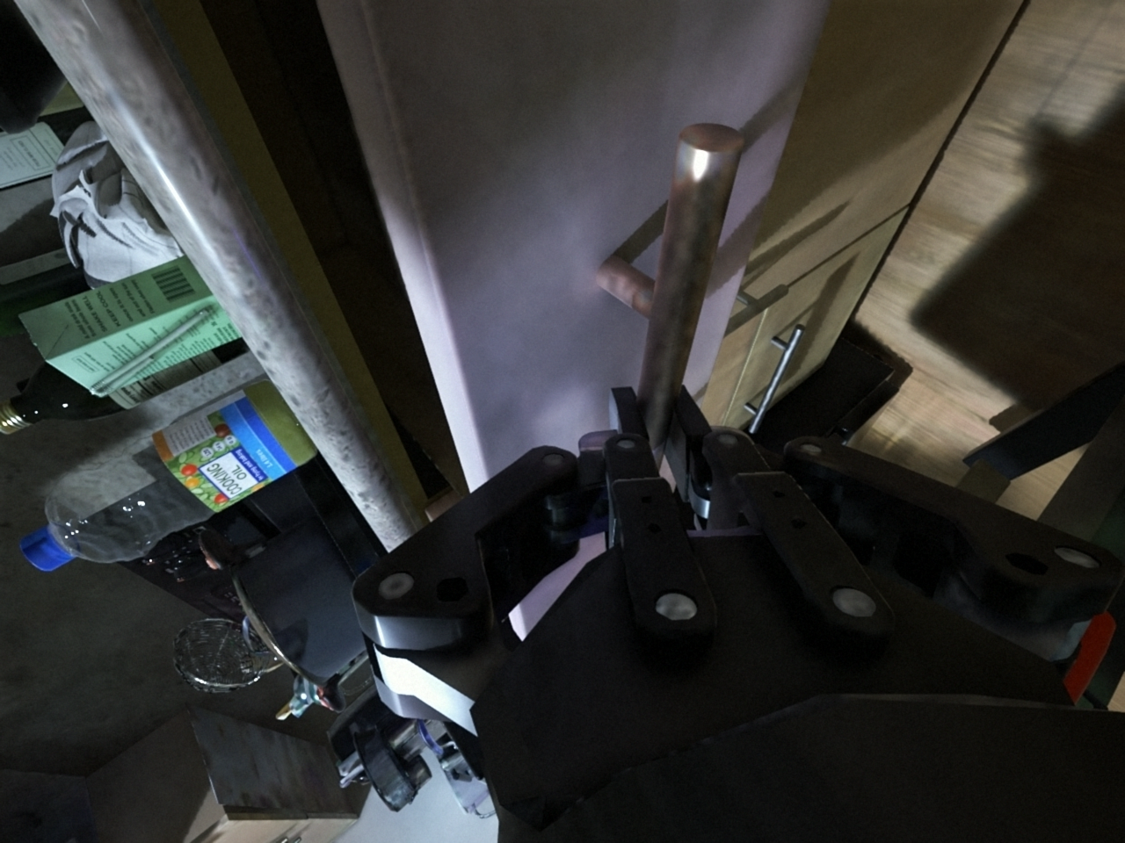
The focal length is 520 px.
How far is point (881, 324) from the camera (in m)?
0.907
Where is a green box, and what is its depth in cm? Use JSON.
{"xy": [111, 329], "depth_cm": 34.9}
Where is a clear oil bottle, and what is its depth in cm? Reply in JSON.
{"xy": [131, 505], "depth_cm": 52.3}
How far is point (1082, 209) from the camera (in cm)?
63.4
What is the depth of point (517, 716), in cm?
6.8
